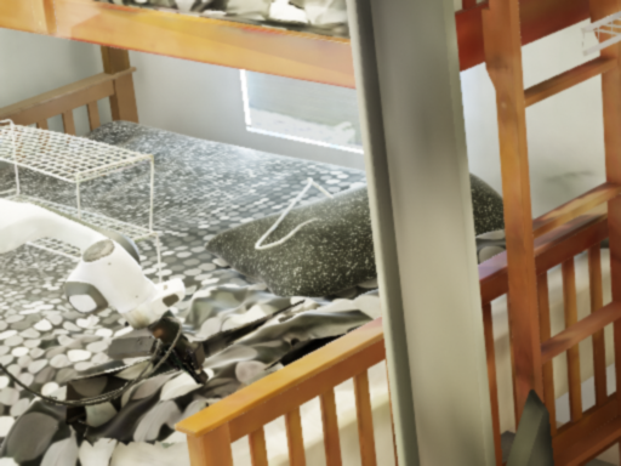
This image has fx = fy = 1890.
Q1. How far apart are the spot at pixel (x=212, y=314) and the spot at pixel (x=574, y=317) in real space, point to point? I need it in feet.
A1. 2.7 ft

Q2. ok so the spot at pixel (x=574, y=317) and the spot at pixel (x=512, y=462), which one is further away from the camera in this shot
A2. The spot at pixel (x=574, y=317)

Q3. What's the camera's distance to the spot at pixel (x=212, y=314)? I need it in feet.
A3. 14.2 ft

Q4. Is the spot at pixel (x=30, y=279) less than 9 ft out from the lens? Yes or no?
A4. No

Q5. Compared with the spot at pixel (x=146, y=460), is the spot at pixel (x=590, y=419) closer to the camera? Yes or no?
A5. No

